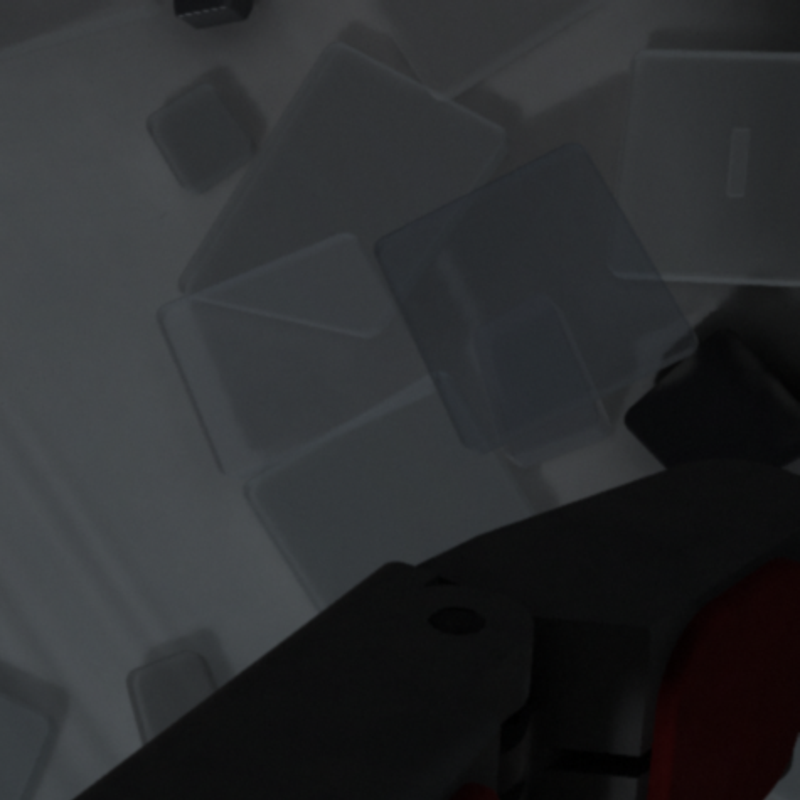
From the image, the width of the translucent square at x=534, y=258 is estimated at 3.4 cm.
In camera coordinates, the translucent square at x=534, y=258 has a depth of 42.0 cm.
